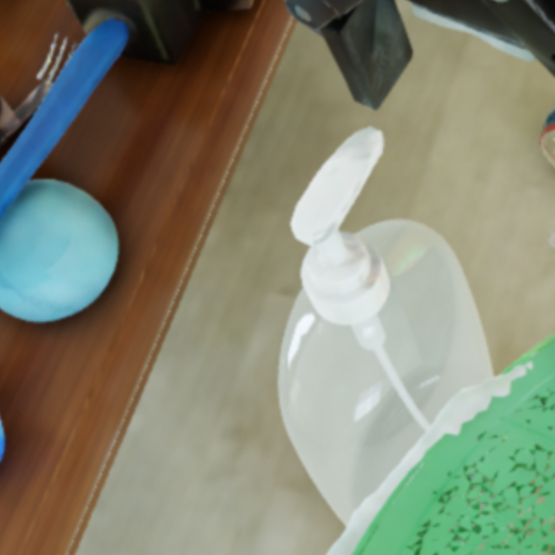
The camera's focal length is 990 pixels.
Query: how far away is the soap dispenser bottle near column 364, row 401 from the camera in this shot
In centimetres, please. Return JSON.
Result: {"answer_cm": 35.5}
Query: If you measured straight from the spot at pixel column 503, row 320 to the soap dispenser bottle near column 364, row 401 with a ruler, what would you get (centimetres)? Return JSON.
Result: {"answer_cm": 23.0}
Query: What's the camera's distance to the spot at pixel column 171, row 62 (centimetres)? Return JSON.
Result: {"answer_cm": 50.0}
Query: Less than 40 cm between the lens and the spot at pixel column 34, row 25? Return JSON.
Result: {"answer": false}
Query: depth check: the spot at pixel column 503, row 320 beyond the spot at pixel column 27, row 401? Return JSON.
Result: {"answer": true}
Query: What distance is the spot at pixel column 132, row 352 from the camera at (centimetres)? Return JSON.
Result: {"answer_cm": 43.4}
